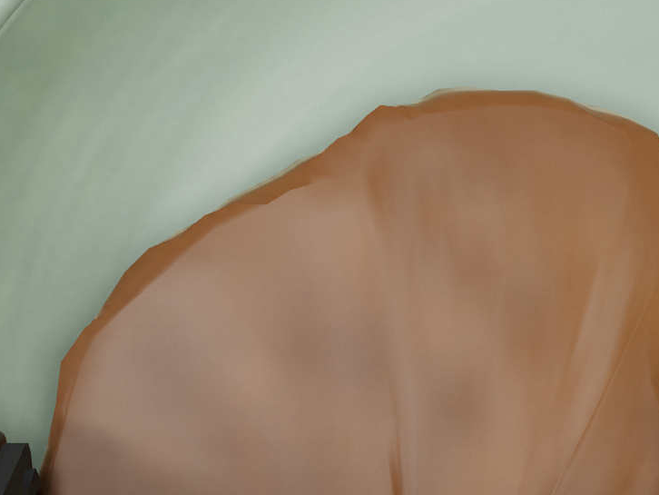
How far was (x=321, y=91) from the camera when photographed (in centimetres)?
12.2

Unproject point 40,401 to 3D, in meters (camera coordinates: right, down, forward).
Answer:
(-0.033, 0.018, 0.109)

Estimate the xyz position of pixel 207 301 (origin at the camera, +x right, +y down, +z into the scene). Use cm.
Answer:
(-1.2, 0.5, 9.3)

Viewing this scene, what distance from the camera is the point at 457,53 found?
0.406 ft

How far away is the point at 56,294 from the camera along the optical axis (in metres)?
0.111

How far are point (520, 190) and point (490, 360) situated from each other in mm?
17

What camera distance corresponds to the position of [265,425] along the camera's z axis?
90 mm

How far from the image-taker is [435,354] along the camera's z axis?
0.304ft

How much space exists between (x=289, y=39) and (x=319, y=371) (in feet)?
0.157

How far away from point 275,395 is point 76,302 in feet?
0.109

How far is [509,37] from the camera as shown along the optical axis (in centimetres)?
12.4

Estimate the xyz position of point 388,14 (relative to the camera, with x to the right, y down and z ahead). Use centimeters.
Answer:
(0.7, -3.0, 12.4)

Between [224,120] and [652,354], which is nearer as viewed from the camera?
[652,354]

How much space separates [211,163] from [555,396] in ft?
0.166

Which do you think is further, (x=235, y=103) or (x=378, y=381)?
(x=235, y=103)

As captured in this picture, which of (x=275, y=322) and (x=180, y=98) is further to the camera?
(x=180, y=98)

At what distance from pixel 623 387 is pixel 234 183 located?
0.052 meters

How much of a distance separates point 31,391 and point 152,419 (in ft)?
0.084

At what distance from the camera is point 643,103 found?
4.85 inches

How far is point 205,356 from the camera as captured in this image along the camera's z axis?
0.091 meters

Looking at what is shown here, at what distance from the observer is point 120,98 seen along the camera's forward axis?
0.112 metres
